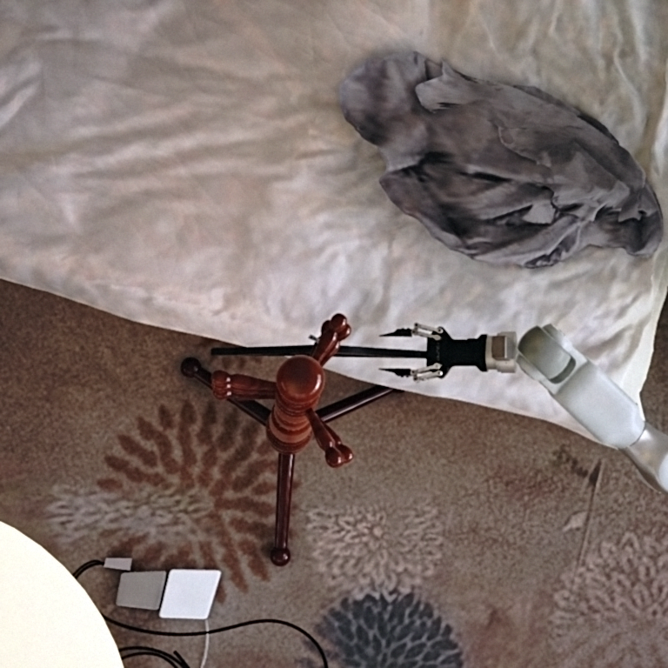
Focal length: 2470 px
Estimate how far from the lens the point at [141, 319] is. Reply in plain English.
Its depth is about 5.23 m.
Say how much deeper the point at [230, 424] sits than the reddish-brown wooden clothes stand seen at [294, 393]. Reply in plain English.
My estimate is 1.78 m.
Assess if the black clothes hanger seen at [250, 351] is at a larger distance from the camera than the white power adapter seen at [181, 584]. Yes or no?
no
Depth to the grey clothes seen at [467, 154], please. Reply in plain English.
That's 5.07 m.
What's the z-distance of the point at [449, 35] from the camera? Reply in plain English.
Approximately 5.22 m.
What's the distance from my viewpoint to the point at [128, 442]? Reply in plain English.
It's roughly 5.72 m from the lens.
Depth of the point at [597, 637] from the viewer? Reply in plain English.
About 5.65 m from the camera.
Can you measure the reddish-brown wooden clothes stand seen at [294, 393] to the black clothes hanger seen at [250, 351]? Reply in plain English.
Estimated: 0.61 m.
